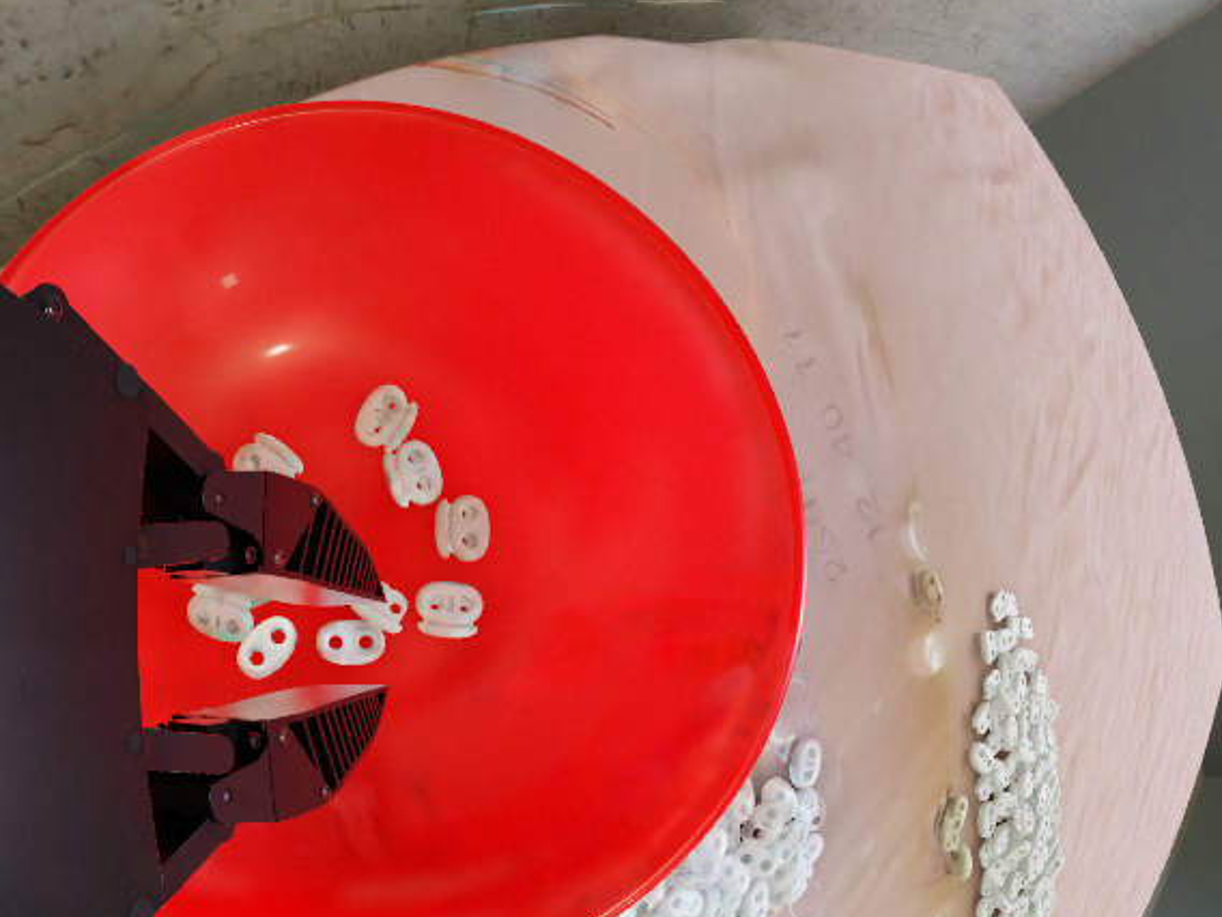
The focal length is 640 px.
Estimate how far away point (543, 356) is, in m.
0.225
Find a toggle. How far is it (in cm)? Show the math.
Position in the image: (407, 474)
Opposite edges: (402, 443), (423, 505)
Apparent span = sqrt((423 - 402)**2 + (505 - 443)**2) = 65 px
Actual span ~ 2.3 cm
Depth = focal length * actual span / apparent span = 640 * 2.3 / 65 = 22.6 cm
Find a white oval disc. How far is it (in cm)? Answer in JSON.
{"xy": [345, 629], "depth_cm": 19.8}
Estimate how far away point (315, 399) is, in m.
0.210
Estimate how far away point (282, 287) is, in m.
0.193
